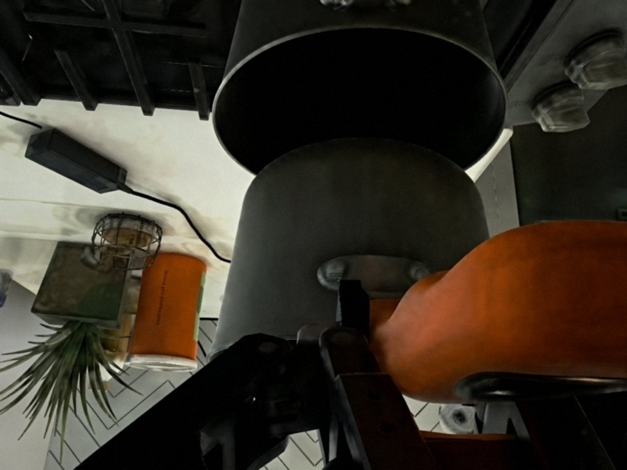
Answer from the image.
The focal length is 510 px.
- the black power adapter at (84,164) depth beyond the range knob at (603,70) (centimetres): 19.0
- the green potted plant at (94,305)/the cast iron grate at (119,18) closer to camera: cast iron grate
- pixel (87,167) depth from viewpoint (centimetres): 67.6
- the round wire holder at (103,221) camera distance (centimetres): 90.7
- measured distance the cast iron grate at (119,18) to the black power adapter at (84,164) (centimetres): 29.2
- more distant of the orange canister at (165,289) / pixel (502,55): orange canister at (165,289)
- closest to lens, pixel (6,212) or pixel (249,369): pixel (249,369)
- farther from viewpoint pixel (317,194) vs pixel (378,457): pixel (317,194)
